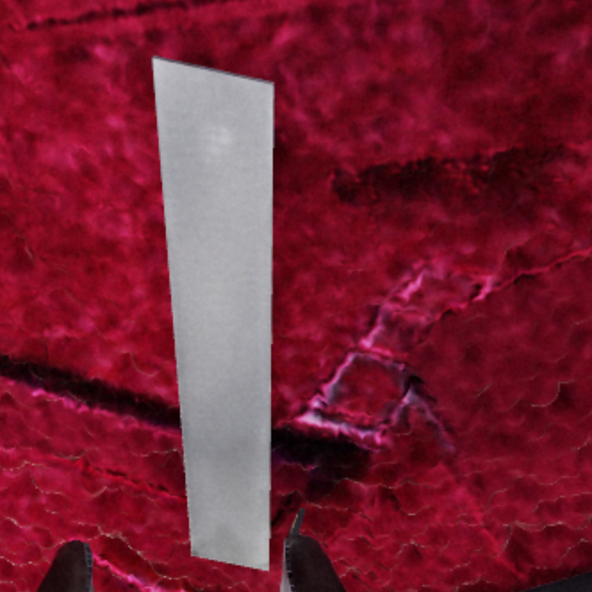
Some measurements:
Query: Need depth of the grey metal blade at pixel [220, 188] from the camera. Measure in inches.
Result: About 4.1 in
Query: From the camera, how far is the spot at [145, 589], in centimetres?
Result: About 15.9 cm
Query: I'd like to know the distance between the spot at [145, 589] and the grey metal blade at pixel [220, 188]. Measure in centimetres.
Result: About 9.7 cm
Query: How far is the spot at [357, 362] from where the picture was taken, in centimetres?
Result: About 12.9 cm
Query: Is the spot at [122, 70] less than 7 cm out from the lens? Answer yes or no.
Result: No
